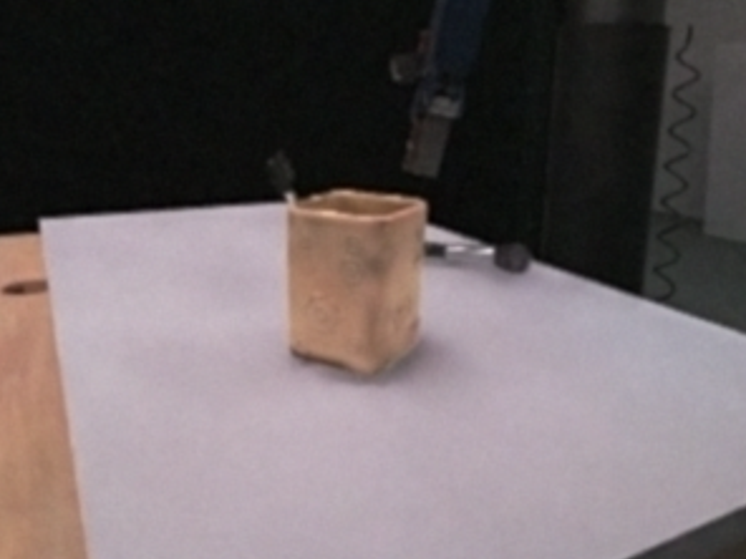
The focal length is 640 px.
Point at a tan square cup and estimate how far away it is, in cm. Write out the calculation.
Pixel: (381, 270)
Edges: (287, 283), (420, 283)
Apparent span = 420 - 287 = 133 px
True span: about 9.3 cm
Depth = focal length * true span / apparent span = 640 * 9.3 / 133 = 44.8 cm
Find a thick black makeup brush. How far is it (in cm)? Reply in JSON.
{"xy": [515, 265], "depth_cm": 67.2}
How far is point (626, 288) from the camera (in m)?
0.968
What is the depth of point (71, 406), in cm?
38.0
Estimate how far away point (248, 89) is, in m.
1.928
